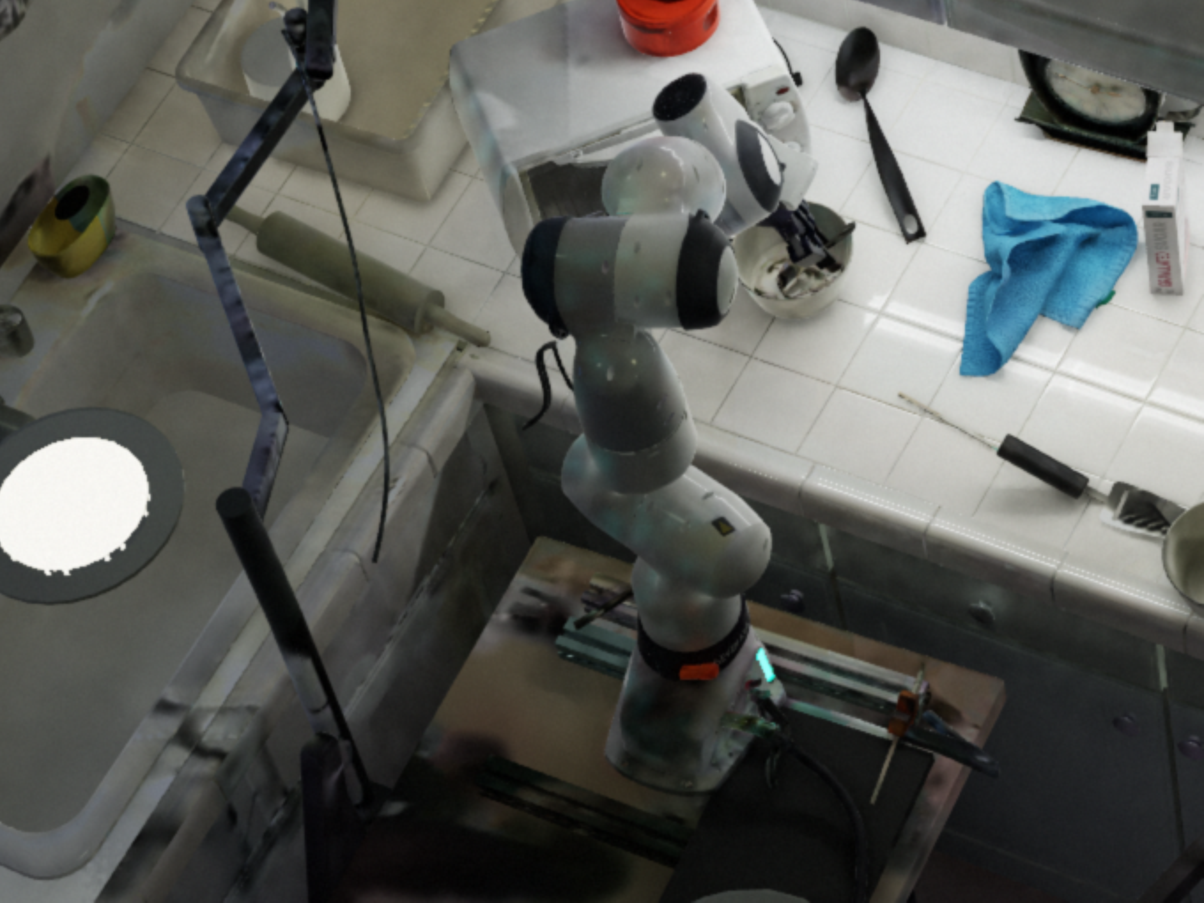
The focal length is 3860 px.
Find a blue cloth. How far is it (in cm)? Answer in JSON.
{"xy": [1073, 270], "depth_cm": 444.5}
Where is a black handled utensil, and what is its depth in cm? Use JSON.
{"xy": [1149, 512], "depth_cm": 423.7}
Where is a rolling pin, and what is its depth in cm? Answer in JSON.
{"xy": [294, 241], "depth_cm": 463.1}
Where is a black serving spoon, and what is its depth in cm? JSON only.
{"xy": [863, 71], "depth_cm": 468.1}
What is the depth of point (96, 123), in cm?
486.1
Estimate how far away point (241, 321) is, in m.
4.135
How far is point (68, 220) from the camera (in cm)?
475.8
